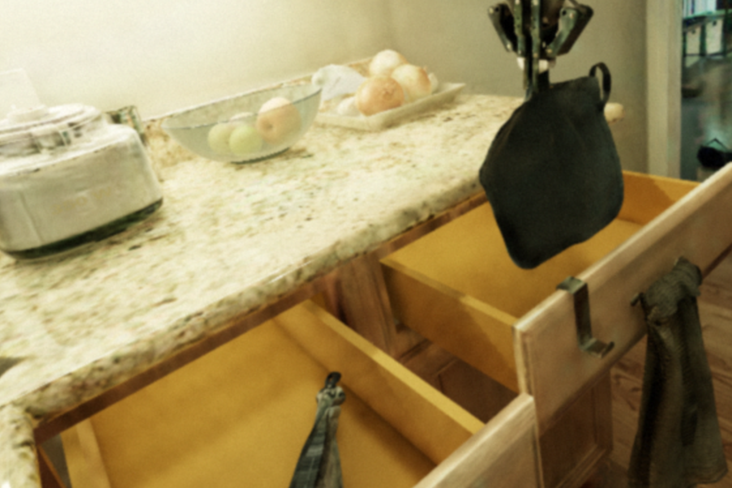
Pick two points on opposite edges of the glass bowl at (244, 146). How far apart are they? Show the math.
True size ≈ 23.9 cm
Edge pixels: (181, 146), (318, 111)
Size in the image = √((318 − 181)² + (146 − 111)²) = 141 px
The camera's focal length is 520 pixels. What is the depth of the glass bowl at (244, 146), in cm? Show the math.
Distance = focal length × true size ÷ size in the image = 520 × 23.9 ÷ 141 = 88.1 cm
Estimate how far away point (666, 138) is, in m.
2.235
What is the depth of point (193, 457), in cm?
55.5
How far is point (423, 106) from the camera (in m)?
1.091
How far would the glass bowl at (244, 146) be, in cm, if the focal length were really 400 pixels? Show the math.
Distance = focal length × true size ÷ size in the image = 400 × 23.9 ÷ 141 = 67.8 cm
